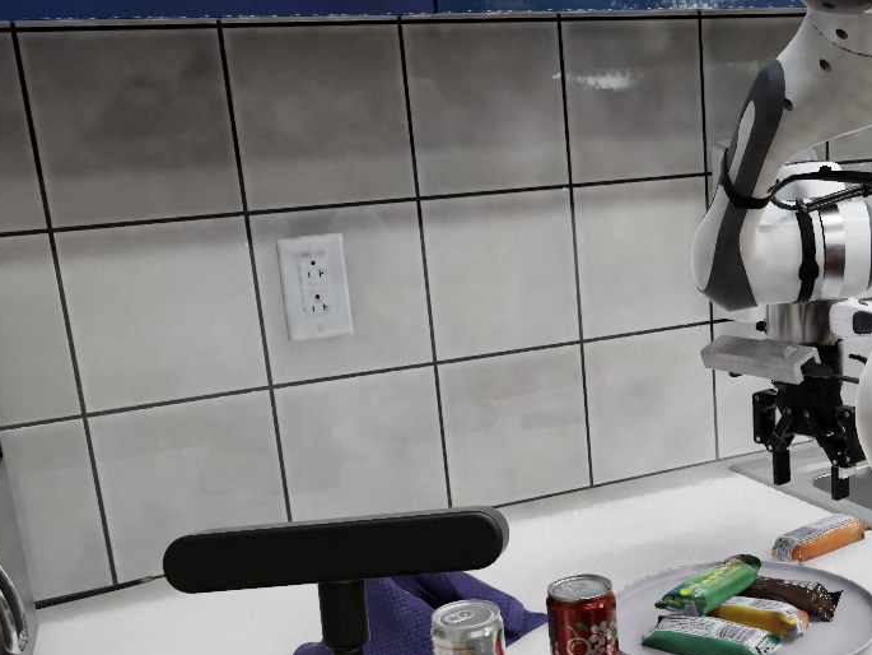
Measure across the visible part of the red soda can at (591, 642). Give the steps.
Physical span ≈ 5.6 cm
Endpoints: (550, 646), (618, 641)
Span in the image = √((618 - 550)² + (646 - 641)²) = 68 px
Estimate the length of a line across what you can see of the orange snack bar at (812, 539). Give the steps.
Physical span ≈ 11.1 cm
Endpoints: (772, 555), (861, 521)
Span in the image = √((861 - 772)² + (555 - 521)²) = 95 px
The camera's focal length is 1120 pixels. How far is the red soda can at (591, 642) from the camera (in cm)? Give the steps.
Depth = focal length × physical span / span in the image = 1120 × 5.6 / 68 = 92.2 cm
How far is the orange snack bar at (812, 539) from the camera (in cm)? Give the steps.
Depth = focal length × physical span / span in the image = 1120 × 11.1 / 95 = 130.9 cm
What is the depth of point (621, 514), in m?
1.412
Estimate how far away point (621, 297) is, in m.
1.489
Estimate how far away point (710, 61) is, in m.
1.479
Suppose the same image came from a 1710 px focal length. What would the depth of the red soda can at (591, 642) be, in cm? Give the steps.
Depth = focal length × physical span / span in the image = 1710 × 5.6 / 68 = 140.8 cm
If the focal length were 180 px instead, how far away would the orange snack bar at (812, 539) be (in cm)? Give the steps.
Depth = focal length × physical span / span in the image = 180 × 11.1 / 95 = 21.0 cm
